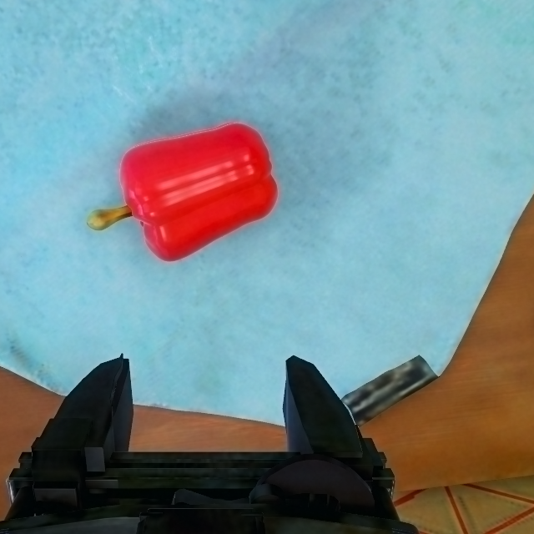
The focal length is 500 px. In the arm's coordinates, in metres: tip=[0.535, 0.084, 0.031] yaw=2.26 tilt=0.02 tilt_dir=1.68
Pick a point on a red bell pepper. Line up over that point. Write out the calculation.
Red bell pepper: pixel (191, 180)
Where the gripper would land: (208, 300)
Offset right in the image: about -0.005 m
Offset up in the image: about 0.066 m
Image right, in the arm's axes = (cos(yaw), sin(yaw)) = (cos(2.26), sin(2.26)) = (-0.636, 0.772)
Image up, in the arm's axes = (-sin(yaw), cos(yaw)) = (-0.772, -0.636)
Move = offset right * image right + offset up * image up = -0.005 * (-0.636, 0.772) + 0.066 * (-0.772, -0.636) = (-0.048, -0.046) m
New position = tip + move = (0.535, 0.084) + (-0.048, -0.046) = (0.487, 0.038) m
Distance to move = sqrt((-0.048)^2 + (-0.046)^2) = 0.066 m
Lined up already (within 0.02 m)? 0.066 >= 0.02, so no
